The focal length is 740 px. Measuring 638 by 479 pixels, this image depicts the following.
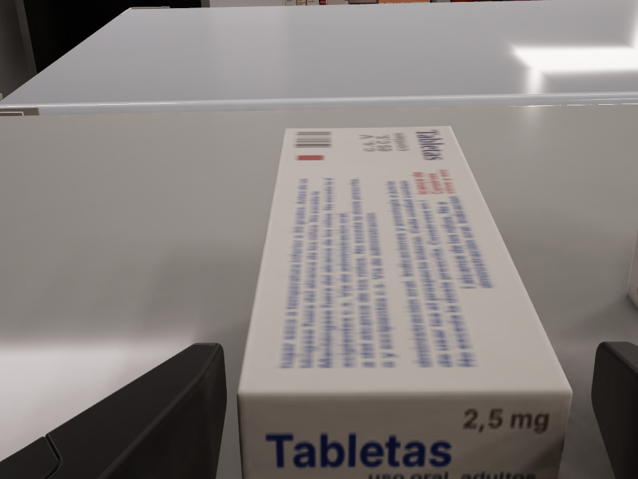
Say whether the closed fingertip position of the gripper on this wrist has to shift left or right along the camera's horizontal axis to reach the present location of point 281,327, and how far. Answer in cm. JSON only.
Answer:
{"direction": "left", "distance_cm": 1.9}

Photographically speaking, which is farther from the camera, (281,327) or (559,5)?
(559,5)

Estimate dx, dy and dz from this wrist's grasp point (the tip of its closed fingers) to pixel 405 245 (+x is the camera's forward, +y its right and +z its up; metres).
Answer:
(0.020, 0.002, 0.019)

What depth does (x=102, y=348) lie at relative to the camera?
19.4 cm

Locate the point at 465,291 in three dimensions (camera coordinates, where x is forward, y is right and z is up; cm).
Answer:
(11.5, 2.3, -0.8)

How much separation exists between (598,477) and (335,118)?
250mm

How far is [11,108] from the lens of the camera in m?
0.40

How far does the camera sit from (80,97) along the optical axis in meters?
0.41

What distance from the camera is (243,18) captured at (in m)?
0.62

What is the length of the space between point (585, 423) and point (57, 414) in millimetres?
120

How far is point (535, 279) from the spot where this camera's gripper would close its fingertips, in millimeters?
124

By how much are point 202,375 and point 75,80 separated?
39.4 centimetres

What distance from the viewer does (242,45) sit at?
1.730 feet

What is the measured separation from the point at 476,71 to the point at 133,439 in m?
0.41

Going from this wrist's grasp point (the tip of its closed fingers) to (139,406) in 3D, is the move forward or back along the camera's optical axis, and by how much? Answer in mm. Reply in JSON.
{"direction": "back", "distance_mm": 26}

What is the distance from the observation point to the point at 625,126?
1.141ft

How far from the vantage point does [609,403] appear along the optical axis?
10.1 centimetres

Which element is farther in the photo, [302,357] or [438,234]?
[438,234]

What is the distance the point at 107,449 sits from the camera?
7.3 centimetres

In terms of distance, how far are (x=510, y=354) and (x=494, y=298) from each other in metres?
0.01

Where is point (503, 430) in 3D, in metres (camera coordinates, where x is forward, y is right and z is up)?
(0.096, 0.024, -0.025)

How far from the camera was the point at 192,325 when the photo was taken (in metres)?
0.20

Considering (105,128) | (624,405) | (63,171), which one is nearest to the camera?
(624,405)

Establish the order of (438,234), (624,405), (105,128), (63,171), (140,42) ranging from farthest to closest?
(140,42), (105,128), (63,171), (438,234), (624,405)

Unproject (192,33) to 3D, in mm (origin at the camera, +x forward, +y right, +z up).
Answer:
(570, -97, 158)

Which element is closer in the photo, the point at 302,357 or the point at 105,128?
the point at 302,357

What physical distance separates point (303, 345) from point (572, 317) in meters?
0.12
